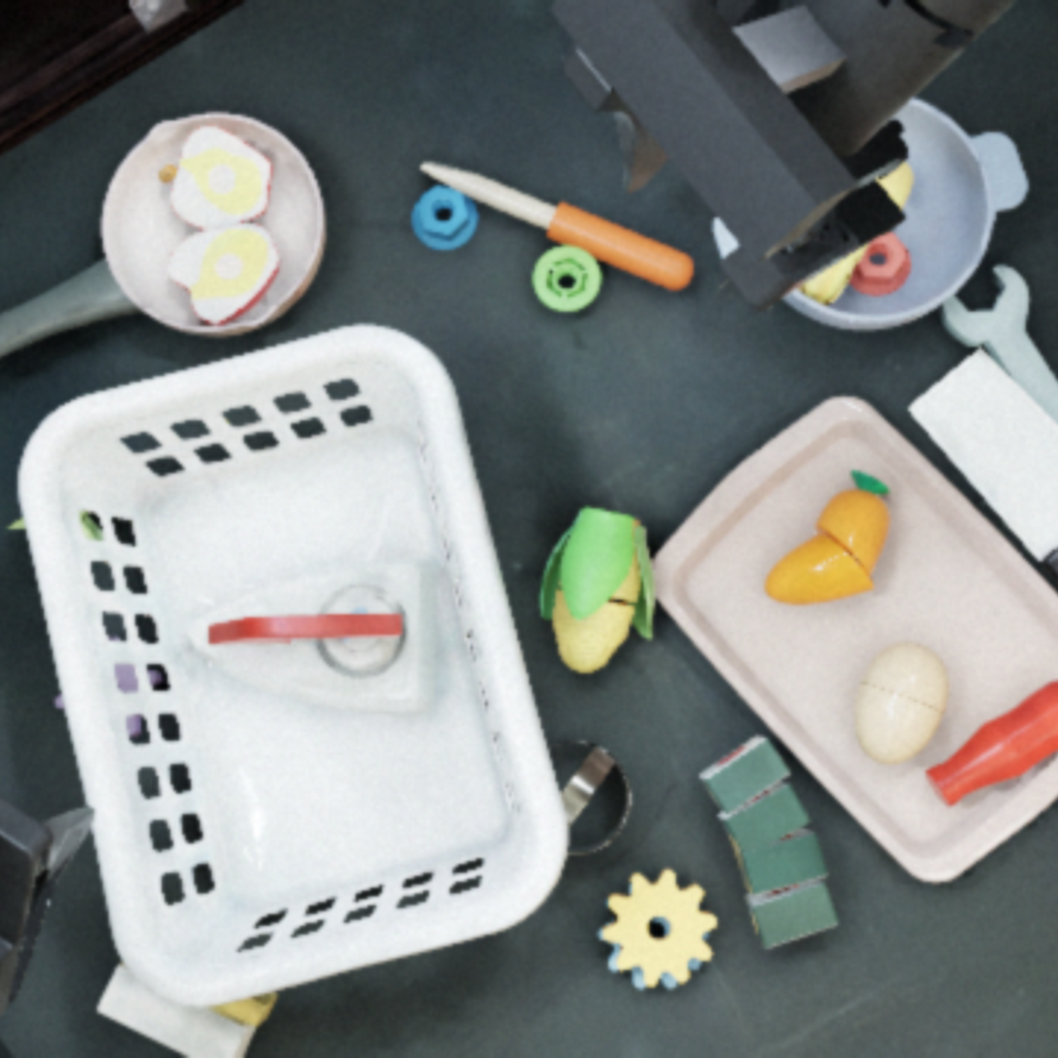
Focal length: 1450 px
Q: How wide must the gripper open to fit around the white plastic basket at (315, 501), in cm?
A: 19.9 centimeters
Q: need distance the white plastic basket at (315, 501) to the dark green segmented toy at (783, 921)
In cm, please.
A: 31.4 centimeters
